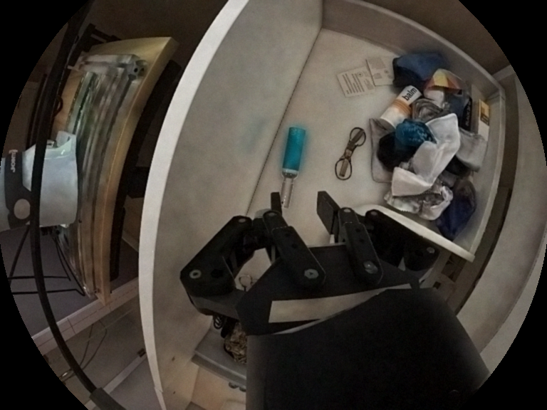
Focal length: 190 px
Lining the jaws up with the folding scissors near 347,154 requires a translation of 8.7 cm to the right and 2.5 cm up.
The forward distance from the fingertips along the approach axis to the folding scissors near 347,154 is 9.5 cm.
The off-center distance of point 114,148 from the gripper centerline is 26.9 cm to the left.
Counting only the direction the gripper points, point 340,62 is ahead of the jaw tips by 14.5 cm.
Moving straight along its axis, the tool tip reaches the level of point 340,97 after 12.6 cm.
